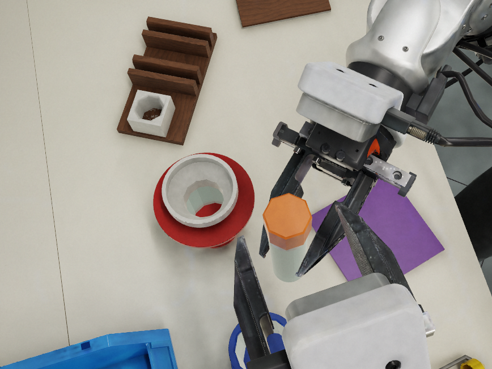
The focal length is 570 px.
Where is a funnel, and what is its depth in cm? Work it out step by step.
Pixel: (191, 175)
Opposite edges: (161, 191), (237, 191)
Span in the image = 237 - 161 = 76 px
Real span ≈ 6.4 cm
Distance = focal length × real span / span in the image = 570 × 6.4 / 76 = 48.0 cm
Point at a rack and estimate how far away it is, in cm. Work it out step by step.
Pixel: (180, 61)
Opposite edges: (146, 138), (182, 22)
Span in the image = √((182 - 146)² + (138 - 22)²) = 121 px
Real span ≈ 13.4 cm
Distance = focal length × real span / span in the image = 570 × 13.4 / 121 = 63.1 cm
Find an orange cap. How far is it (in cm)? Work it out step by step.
Pixel: (283, 233)
Opposite edges: (279, 196), (296, 247)
Span in the image = √((296 - 279)² + (247 - 196)²) = 54 px
Real span ≈ 3.1 cm
Distance = focal length × real span / span in the image = 570 × 3.1 / 54 = 32.7 cm
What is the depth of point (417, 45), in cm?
35.5
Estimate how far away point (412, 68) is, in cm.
35.5
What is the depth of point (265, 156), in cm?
59.6
